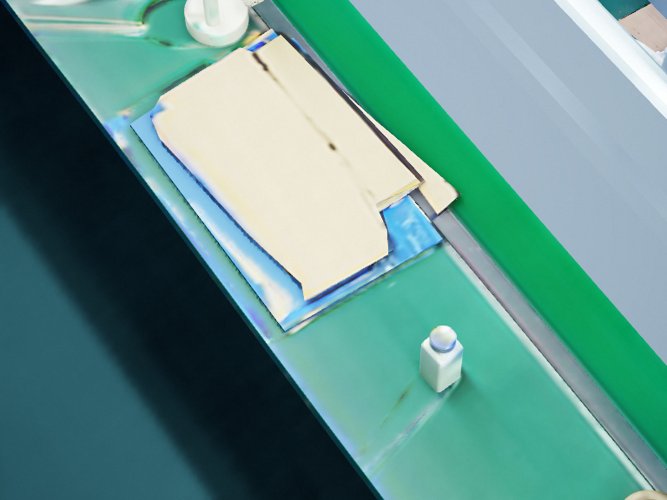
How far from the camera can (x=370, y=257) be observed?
2704 mm

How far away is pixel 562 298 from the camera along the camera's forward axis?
269.6cm

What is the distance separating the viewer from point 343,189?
2.769m

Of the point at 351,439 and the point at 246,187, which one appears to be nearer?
the point at 351,439

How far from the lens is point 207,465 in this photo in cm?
344.0

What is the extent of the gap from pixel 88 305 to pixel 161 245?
0.206 metres

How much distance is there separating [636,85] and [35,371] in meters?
2.207

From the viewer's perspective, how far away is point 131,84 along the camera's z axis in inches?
114.86

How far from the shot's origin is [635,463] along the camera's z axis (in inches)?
100.38

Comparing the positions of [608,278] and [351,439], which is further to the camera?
[351,439]

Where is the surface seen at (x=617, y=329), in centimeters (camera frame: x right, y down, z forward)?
(43.9, 12.3, 266.7)

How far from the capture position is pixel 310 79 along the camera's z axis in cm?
287.9

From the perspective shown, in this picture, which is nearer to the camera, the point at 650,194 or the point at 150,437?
the point at 650,194

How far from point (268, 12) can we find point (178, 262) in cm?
84.8

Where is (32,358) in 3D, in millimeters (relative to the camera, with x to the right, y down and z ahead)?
(-622, 223, 3567)

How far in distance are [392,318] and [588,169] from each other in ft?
3.909

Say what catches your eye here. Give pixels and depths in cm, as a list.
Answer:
- flat carton (435, 192): 277.9 cm
- small white bottle (434, 369): 256.1 cm

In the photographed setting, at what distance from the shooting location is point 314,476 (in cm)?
342.5
